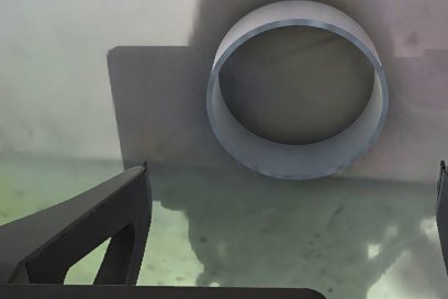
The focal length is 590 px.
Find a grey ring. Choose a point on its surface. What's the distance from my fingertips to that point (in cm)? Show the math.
Where the fingertips would meet: pixel (292, 185), depth: about 16.7 cm
Grey ring: pixel (338, 153), depth: about 21.1 cm
Forward = object depth - fingertip depth = 21.1 - 16.7 = 4.4 cm
Right of the fingertips: about 1.7 cm
Down from the fingertips: about -0.4 cm
Distance = sqrt(forward^2 + right^2 + down^2) = sqrt(4.4^2 + 1.7^2 + (-0.4)^2) = 4.7 cm
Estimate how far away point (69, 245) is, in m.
0.112
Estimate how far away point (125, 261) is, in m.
0.149
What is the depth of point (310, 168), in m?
0.210
